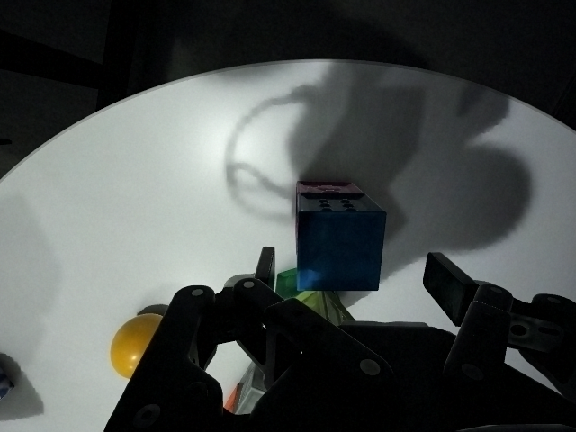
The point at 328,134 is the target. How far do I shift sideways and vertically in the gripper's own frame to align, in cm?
The in-plane displacement from the gripper axis to the point at 328,134 amounts to 0.1 centimeters left and 6.7 centimeters up.
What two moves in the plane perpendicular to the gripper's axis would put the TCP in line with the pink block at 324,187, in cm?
To line the gripper up with the pink block at 324,187 in its own frame, it should move 0.6 centimeters left and 2.2 centimeters up.
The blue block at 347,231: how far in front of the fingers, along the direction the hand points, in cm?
The forward distance from the fingertips along the tool axis to the blue block at 347,231 is 0.6 centimeters.
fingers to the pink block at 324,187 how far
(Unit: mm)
The distance from the fingertips to the pink block at 324,187 is 91 millimeters.
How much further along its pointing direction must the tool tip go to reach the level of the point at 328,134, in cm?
Moving straight along its axis, the tool tip reaches the level of the point at 328,134 after 11.2 centimeters.
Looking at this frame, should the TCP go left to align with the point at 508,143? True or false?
false
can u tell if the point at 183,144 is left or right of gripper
The point at 183,144 is positioned to the gripper's left.
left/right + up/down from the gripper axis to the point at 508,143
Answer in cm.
The in-plane displacement from the gripper axis to the point at 508,143 amounts to 16.8 centimeters right and 5.9 centimeters up.
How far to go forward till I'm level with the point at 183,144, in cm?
In the pointing direction, the distance still to close between the jaws and the point at 183,144 is 11.1 centimeters.
